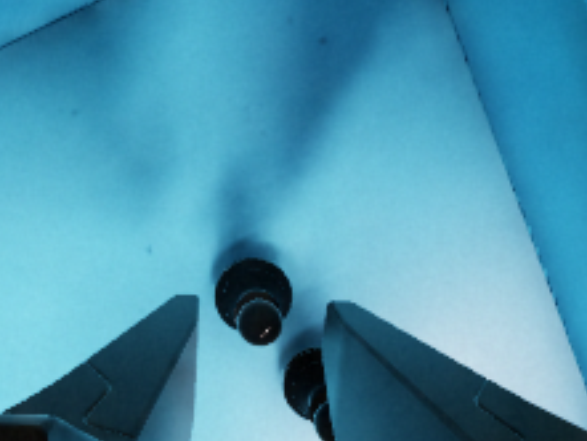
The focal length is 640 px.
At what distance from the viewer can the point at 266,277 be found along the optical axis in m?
0.13

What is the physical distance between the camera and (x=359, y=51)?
0.13m

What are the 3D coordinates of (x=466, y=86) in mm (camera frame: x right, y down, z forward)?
(33, -26, 133)

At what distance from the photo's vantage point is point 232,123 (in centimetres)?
12.8

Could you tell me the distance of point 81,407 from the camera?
0.199ft

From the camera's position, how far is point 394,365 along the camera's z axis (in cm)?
8.0

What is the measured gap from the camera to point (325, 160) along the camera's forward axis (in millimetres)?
132

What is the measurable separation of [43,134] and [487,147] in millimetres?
89

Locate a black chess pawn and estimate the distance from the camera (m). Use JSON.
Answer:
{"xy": [258, 317], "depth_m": 0.110}

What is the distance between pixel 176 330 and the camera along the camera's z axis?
86 millimetres

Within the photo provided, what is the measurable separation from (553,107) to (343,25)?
0.137ft

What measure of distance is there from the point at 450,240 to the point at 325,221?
0.03 meters

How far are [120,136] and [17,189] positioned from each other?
24 millimetres

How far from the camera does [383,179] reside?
5.29 inches

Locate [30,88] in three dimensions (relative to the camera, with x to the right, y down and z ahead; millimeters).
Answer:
(-52, -26, 122)
